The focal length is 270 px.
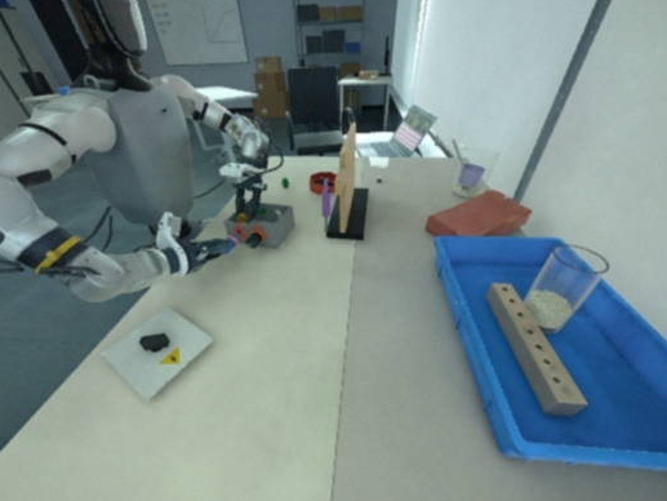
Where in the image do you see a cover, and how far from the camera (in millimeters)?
[150, 358], 393 millimeters

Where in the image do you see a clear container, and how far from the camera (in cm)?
[472, 169], 73.8 cm

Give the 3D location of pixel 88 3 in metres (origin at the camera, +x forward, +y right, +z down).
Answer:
(0.402, -0.377, -0.381)

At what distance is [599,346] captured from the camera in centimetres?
40.7

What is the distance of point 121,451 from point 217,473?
12.4 cm

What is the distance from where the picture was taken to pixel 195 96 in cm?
65.1

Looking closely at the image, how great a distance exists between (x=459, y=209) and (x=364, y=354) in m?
0.449

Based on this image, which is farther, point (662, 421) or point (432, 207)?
point (432, 207)

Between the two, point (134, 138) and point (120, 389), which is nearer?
point (120, 389)

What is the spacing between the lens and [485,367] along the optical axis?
325mm

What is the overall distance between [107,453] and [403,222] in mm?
670

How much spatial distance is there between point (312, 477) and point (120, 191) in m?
0.619

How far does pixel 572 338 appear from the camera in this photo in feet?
1.370

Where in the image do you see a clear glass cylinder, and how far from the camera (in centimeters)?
(545, 296), 39.5 centimeters

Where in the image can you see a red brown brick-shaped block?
(481,220)

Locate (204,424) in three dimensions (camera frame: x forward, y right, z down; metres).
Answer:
(0.335, -0.163, 0.219)

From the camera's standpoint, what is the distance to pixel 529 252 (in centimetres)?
54.0

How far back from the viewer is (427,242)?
24.78 inches

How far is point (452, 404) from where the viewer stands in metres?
0.350

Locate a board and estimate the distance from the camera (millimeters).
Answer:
[342, 216], 604 millimeters

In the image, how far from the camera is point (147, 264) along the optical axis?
42.3 cm
